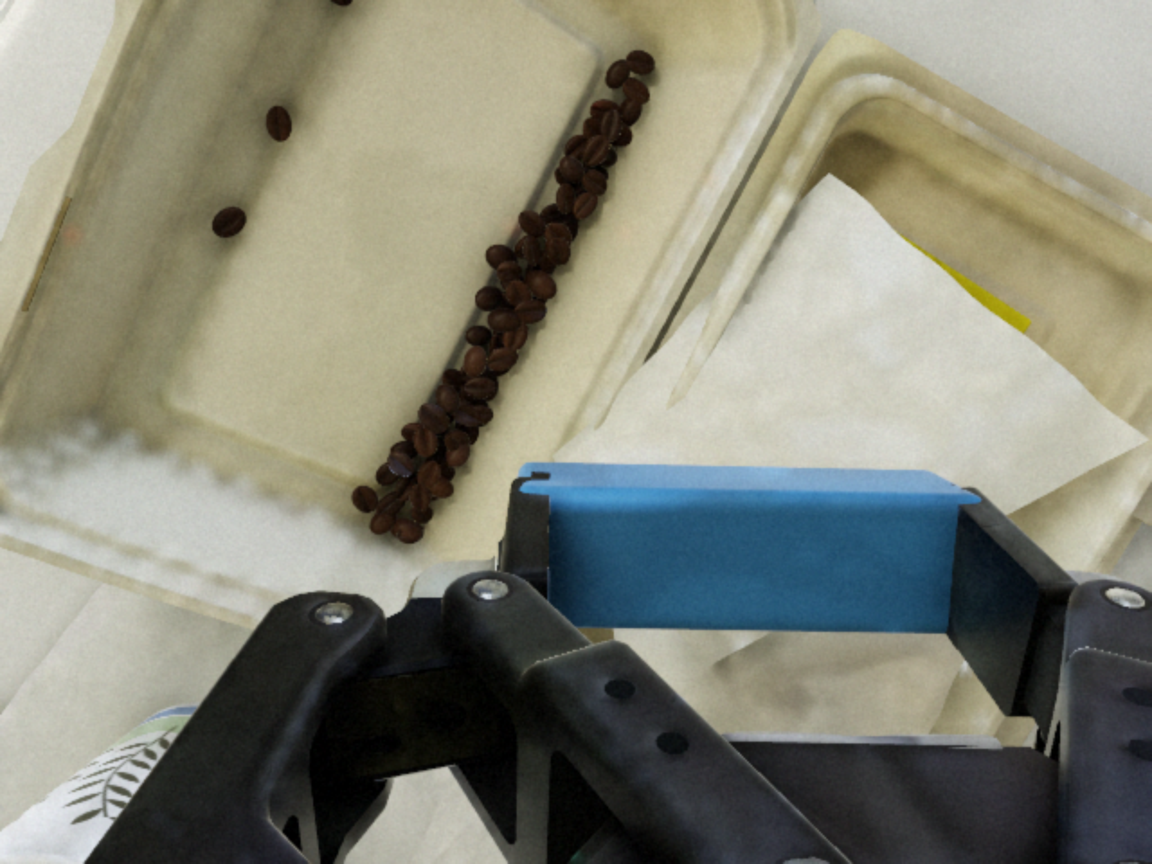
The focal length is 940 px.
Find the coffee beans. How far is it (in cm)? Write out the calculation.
Position in the image: (503, 317)
Endpoints: (492, 352), (506, 297)
Span in pixels = √((506 − 492)² + (352 − 297)²) = 57 px
True span ≈ 1.9 cm
Distance from the camera = focal length × true span / span in pixels = 940 × 1.9 / 57 = 31.3 cm
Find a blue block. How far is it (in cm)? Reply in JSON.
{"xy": [719, 522], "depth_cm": 15.1}
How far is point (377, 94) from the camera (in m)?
0.281
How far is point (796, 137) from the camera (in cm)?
28.0
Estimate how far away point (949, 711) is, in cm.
31.7
